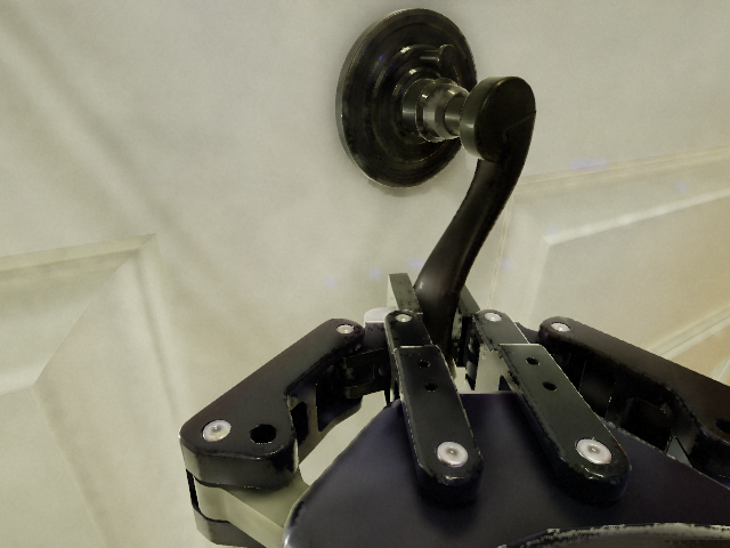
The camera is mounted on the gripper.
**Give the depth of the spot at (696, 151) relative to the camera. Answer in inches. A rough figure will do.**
about 12 inches

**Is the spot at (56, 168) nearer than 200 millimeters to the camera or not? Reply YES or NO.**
YES

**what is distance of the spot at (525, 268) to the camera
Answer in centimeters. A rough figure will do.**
about 27 centimeters

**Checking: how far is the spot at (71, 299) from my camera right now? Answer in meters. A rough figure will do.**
about 0.14 meters

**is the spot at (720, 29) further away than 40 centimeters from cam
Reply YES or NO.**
NO

